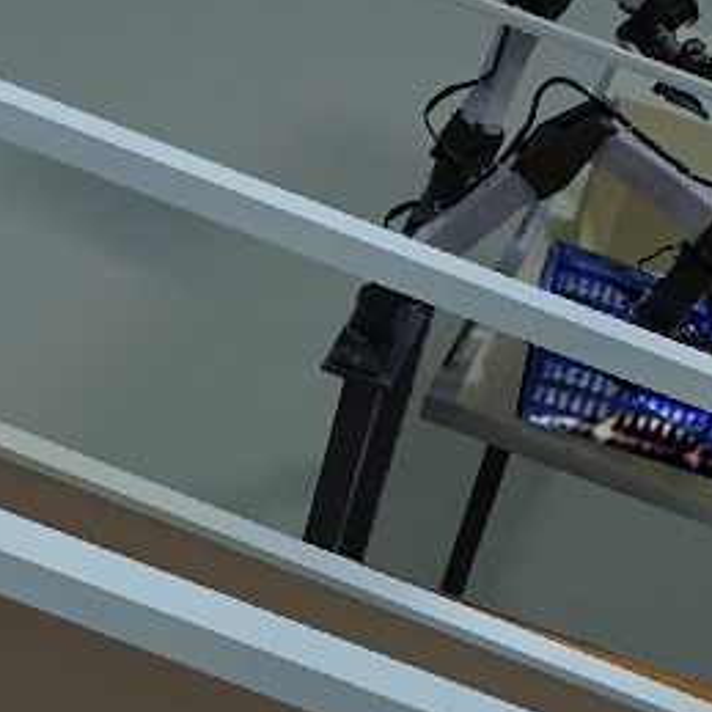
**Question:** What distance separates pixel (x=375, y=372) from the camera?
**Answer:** about 2.26m

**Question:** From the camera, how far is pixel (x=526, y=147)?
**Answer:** about 2.19m

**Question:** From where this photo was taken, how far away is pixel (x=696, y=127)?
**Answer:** about 2.72m

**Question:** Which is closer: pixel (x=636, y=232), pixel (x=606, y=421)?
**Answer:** pixel (x=606, y=421)

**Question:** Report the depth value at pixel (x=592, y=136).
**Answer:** about 2.10m

